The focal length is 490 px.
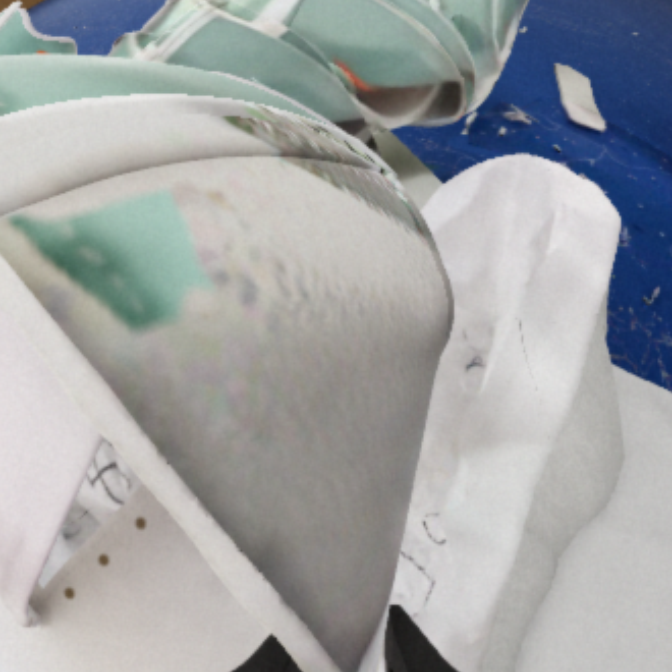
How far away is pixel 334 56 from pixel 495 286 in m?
0.198

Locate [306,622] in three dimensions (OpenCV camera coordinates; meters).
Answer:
(-0.004, 0.035, 0.054)

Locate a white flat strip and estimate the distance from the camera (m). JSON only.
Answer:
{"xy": [577, 110], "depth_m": 0.771}

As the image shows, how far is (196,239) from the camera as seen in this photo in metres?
0.059

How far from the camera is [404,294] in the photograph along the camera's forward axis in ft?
0.300

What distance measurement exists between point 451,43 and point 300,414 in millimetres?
412

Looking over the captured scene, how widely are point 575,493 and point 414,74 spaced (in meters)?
0.352

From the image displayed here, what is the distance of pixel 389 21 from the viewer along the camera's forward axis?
1.057ft

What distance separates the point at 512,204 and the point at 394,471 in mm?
304

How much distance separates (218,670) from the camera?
13.6 cm

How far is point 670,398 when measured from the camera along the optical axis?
44.7cm

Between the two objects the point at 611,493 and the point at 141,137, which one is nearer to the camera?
the point at 141,137

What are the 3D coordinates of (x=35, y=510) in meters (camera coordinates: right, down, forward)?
(-0.061, 0.031, 0.082)

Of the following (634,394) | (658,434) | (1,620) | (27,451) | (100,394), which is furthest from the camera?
(634,394)

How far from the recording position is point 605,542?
0.362 m

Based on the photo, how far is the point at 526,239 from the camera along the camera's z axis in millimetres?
333

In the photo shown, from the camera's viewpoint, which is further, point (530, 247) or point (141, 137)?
point (530, 247)

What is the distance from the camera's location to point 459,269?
0.315 m
